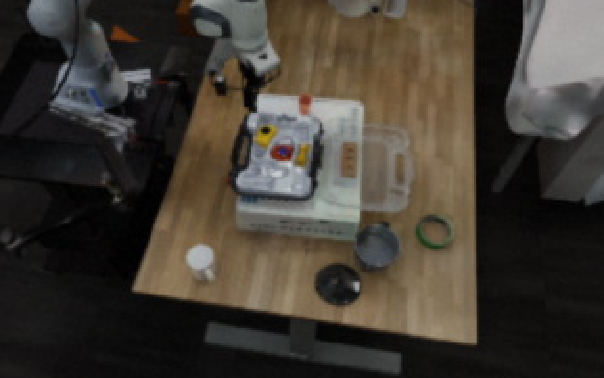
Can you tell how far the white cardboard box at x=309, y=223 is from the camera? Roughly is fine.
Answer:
1.4 m
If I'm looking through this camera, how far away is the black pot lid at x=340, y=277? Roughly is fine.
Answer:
1.4 m
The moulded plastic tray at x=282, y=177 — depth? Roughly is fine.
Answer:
1.4 m
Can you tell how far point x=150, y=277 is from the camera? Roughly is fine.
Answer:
1.4 m
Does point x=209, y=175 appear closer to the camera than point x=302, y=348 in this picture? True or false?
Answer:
True
